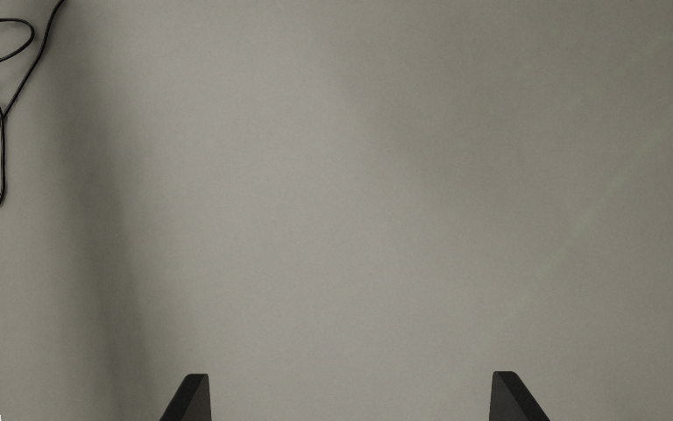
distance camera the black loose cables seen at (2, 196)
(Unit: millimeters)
approx. 547 millimeters
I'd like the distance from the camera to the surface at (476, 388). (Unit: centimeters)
approx. 37.5 centimeters
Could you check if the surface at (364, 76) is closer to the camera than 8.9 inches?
no
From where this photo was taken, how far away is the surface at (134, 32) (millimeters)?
approx. 550 millimeters
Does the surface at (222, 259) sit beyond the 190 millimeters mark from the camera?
yes
